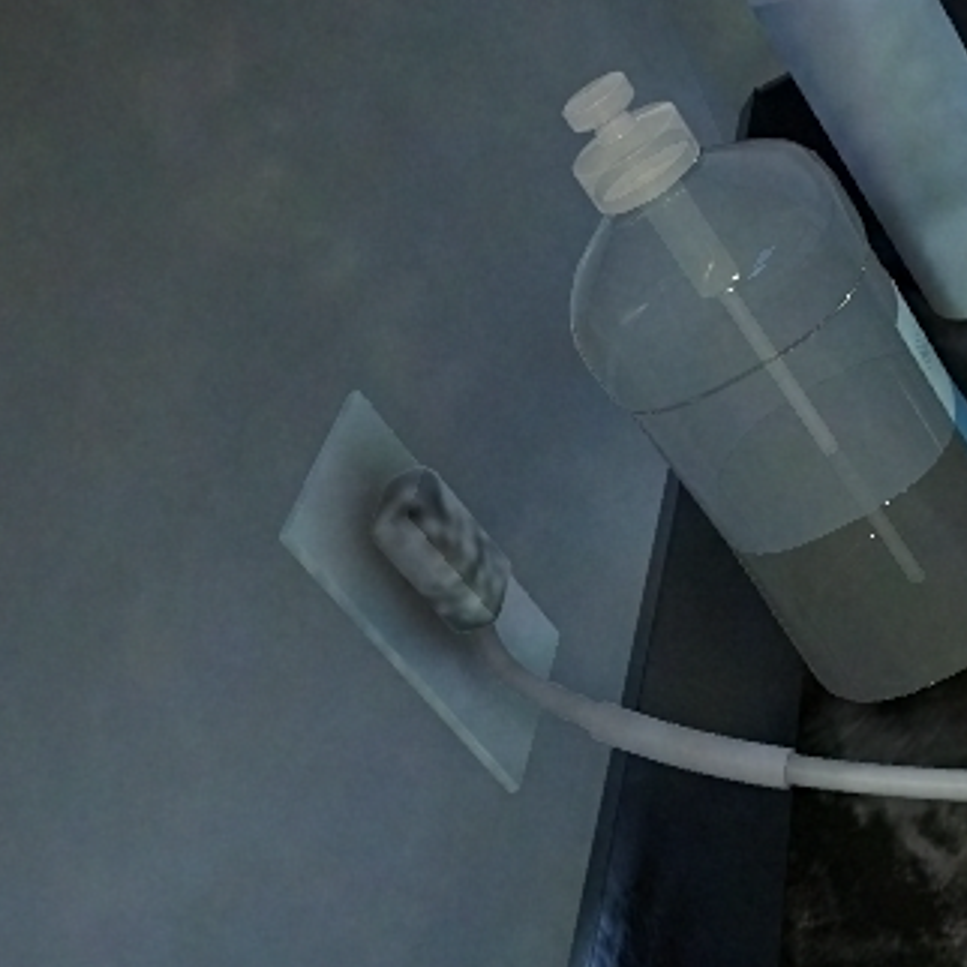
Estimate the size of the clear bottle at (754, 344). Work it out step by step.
Physical size ≈ 26.6 cm
Edge pixels: (594, 79), (954, 673)
Size in pixels = √((954 - 594)² + (673 - 79)²) = 695 px
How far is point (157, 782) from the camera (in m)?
0.385
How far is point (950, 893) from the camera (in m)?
0.562
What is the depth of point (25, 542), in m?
0.378
